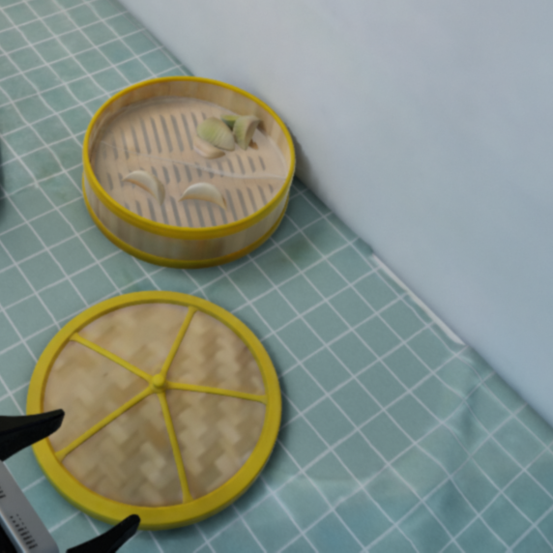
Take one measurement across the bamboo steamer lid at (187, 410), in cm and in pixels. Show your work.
True size ≈ 25.6 cm
Edge pixels: (26, 410), (281, 410)
Apparent size = 281 - 26 = 255 px
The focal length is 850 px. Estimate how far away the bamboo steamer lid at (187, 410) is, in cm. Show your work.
Depth = focal length · true size / apparent size = 850 · 25.6 / 255 = 85.3 cm
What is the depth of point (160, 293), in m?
0.95
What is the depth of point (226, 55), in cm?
112.9
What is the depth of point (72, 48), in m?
1.22
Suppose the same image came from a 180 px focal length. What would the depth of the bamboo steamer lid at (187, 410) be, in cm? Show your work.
Depth = focal length · true size / apparent size = 180 · 25.6 / 255 = 18.1 cm
